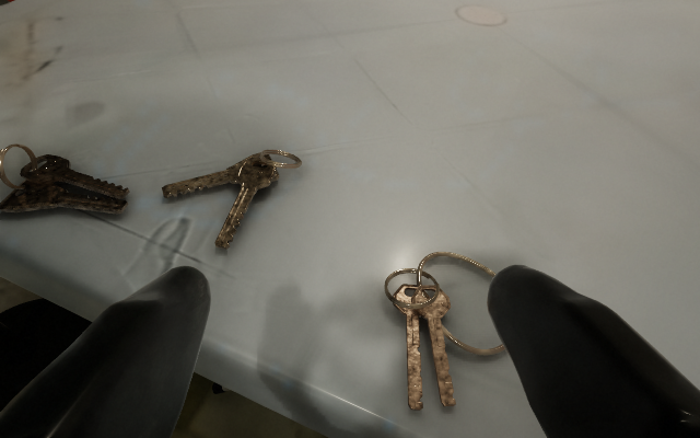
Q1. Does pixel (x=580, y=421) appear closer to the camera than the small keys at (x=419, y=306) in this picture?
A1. yes

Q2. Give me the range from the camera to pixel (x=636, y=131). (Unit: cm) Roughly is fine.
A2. 27

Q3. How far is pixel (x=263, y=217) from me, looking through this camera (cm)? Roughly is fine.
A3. 20

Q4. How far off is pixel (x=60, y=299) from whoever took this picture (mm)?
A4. 195

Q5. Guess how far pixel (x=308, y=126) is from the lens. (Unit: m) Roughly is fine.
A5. 0.25

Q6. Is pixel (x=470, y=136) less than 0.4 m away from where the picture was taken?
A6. yes

